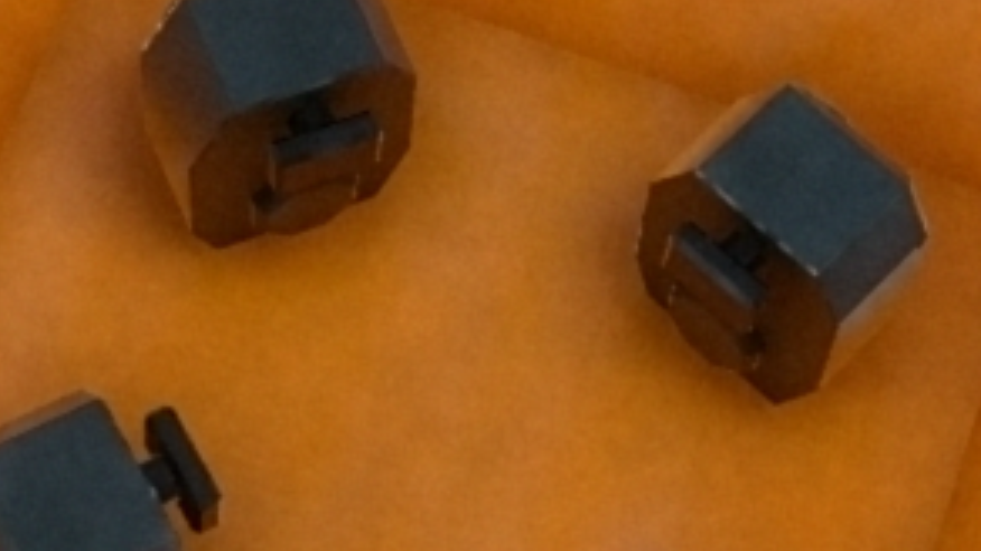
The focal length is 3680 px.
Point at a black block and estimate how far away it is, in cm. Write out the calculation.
Position in the image: (304, 48)
Edges: (155, 146), (402, 40)
Size in the image = sqrt((402 - 155)**2 + (146 - 40)**2) = 269 px
Actual size ~ 2.5 cm
Distance from the camera = focal length * actual size / size in the image = 3680 * 2.5 / 269 = 34.2 cm
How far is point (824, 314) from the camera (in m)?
0.32
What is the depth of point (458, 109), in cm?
34.6
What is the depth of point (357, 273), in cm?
33.9
